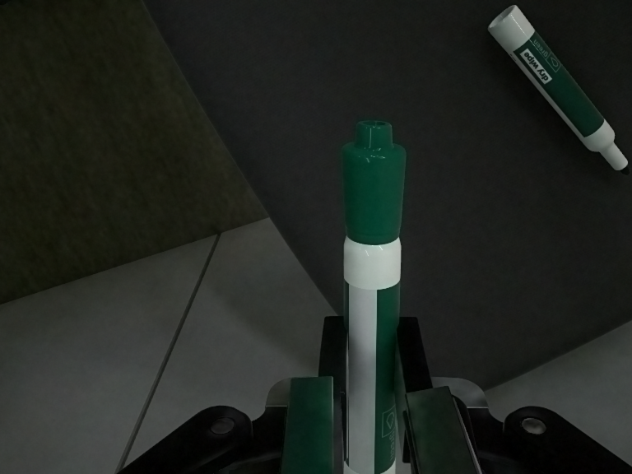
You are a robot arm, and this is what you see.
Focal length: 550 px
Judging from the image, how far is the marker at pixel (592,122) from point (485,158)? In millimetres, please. about 59 millimetres
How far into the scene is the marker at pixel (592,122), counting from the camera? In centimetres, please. about 28.4 centimetres
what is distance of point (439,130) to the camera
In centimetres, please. about 30.5 centimetres
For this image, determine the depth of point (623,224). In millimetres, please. about 320 millimetres
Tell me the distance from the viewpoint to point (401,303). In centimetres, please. about 34.3 centimetres
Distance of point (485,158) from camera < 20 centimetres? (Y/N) N
